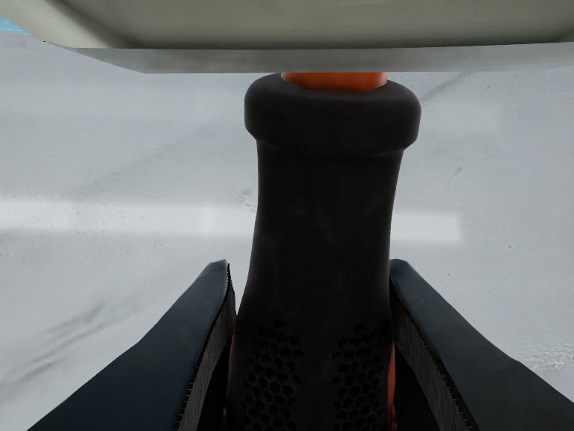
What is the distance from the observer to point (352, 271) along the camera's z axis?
9.3 cm

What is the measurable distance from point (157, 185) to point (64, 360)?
9.7cm

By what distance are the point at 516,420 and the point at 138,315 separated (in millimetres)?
235

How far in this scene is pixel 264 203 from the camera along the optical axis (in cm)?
9.3

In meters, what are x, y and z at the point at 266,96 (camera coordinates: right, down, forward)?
(-0.003, -0.016, 0.086)

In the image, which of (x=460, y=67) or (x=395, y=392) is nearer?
(x=460, y=67)

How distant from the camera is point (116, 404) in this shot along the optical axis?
0.222 ft

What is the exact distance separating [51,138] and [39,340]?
96 mm

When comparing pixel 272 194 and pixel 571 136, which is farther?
pixel 571 136

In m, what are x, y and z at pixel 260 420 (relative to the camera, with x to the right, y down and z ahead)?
(-0.004, 0.031, 0.100)

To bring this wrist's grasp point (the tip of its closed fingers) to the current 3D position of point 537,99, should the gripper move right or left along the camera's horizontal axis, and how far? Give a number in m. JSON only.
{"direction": "right", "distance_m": 0.091}

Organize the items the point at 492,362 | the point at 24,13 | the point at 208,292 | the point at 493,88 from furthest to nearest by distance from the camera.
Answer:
1. the point at 493,88
2. the point at 208,292
3. the point at 492,362
4. the point at 24,13

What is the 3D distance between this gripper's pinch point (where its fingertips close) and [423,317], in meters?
0.03

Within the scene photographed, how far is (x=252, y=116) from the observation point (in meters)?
0.09

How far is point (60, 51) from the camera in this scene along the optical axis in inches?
9.12

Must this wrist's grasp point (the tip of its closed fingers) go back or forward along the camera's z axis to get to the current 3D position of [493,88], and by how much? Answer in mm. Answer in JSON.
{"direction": "forward", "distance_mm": 127}

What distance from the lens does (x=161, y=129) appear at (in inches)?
9.70

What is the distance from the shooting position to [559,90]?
24.7 cm

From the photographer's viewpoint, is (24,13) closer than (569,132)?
Yes

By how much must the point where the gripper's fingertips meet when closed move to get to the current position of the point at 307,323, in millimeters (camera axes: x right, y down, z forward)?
(-1, 3, -24)

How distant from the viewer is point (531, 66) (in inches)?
0.95

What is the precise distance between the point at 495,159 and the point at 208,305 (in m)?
0.19

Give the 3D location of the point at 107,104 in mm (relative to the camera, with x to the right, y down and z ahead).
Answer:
(-66, -41, 241)

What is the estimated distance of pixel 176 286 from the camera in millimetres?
278

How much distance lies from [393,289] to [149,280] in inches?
7.45

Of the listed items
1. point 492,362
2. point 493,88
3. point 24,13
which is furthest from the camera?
point 493,88
